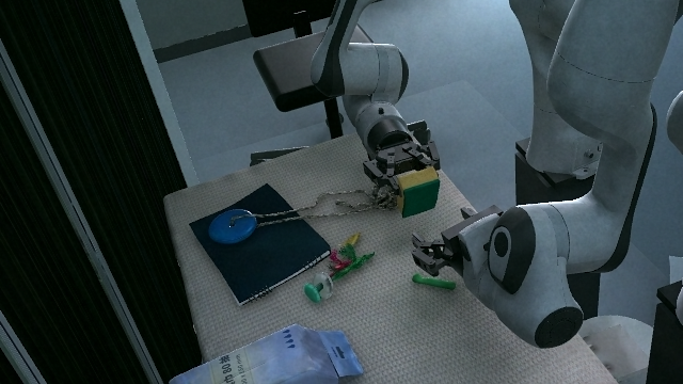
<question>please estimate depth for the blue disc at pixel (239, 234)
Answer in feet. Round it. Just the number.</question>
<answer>5</answer>
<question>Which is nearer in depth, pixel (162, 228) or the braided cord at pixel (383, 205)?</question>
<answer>braided cord at pixel (383, 205)</answer>
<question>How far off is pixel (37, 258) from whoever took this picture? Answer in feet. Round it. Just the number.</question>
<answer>4</answer>
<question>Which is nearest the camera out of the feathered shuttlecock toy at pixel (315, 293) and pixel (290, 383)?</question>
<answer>pixel (290, 383)</answer>
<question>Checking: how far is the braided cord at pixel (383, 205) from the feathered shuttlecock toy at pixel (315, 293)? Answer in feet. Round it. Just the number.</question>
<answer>1</answer>
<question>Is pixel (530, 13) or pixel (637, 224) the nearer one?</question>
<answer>pixel (530, 13)</answer>
